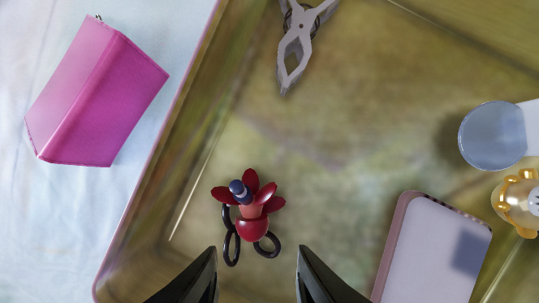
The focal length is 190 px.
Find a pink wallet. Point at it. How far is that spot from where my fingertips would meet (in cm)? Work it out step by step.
Where the fingertips would meet: at (255, 258), depth ≈ 9.5 cm
Pink wallet: at (88, 97), depth ≈ 11.9 cm
Forward = object depth − fingertip depth = 11.9 − 9.5 = 2.4 cm
Right of the fingertips ≈ -10.6 cm
Down from the fingertips ≈ -9.0 cm
Distance = √(forward² + right² + down²) = √(2.4² + (-10.6)² + (-9.0)²) = 14.1 cm
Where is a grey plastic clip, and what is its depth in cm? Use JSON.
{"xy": [294, 43], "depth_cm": 15.2}
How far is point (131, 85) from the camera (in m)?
0.135
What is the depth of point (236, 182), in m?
0.114
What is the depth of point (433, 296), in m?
0.157
